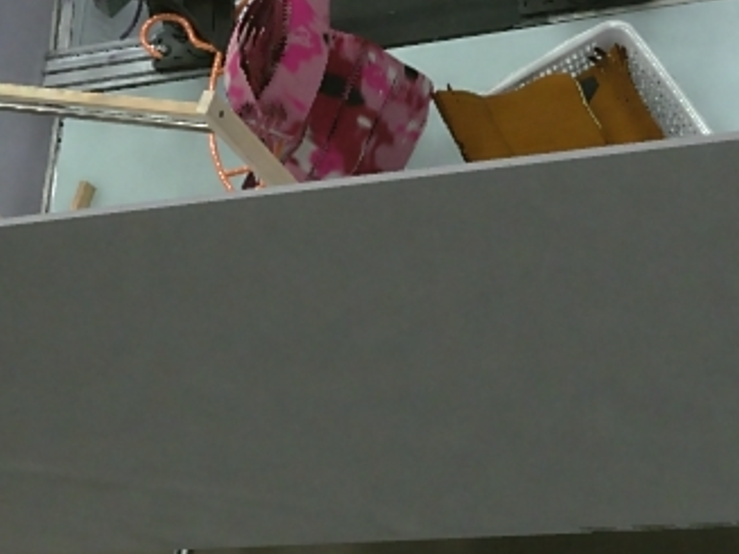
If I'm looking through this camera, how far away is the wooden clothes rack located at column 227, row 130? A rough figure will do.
Maybe 3 ft.
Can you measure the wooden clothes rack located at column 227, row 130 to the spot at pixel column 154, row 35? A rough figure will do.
roughly 3 ft
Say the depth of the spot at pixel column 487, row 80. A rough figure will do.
Approximately 5 ft.
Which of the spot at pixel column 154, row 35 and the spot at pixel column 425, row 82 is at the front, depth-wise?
Looks like the spot at pixel column 425, row 82.
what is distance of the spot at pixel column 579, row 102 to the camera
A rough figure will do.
The spot at pixel column 579, row 102 sits about 5 ft away.
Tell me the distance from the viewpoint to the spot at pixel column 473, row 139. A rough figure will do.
I'd say 5 ft.
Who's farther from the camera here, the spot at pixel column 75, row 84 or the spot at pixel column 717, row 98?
I think the spot at pixel column 75, row 84.
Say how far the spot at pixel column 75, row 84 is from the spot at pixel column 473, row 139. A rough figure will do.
It's about 3 ft.
